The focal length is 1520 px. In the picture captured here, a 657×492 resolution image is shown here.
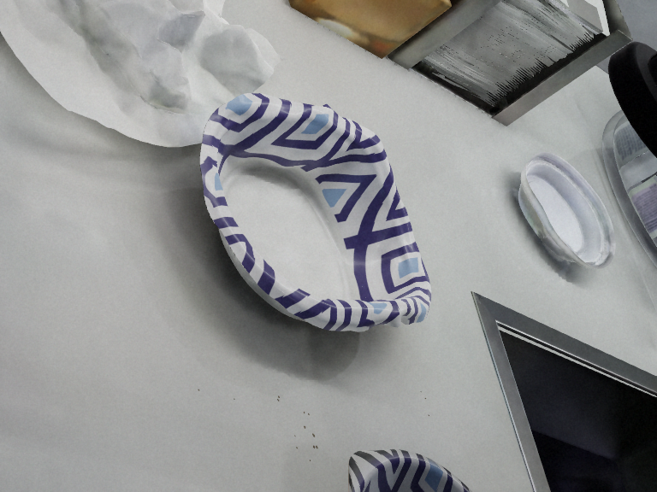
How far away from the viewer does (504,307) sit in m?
0.932

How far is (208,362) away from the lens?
0.674 m

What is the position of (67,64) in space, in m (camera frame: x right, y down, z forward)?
(-0.121, -0.084, 0.703)

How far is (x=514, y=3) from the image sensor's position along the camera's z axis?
99.3cm

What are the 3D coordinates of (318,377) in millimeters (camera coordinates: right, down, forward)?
(-5, 64, 735)

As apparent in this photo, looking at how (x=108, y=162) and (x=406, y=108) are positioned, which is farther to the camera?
(x=406, y=108)

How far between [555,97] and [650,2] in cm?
14.3

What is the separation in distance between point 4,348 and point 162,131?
183mm

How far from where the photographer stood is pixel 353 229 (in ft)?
2.674

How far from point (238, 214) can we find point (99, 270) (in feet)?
0.385

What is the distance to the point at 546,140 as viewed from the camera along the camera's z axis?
1147 millimetres

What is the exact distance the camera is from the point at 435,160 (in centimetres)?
97.4

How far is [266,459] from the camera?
0.668 m

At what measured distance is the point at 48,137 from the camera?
2.206 feet

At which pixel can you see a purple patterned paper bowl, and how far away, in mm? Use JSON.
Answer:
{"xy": [286, 167], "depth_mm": 786}

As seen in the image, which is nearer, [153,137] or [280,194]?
[153,137]

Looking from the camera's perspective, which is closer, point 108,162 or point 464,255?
point 108,162

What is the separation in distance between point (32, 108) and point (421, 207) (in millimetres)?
312
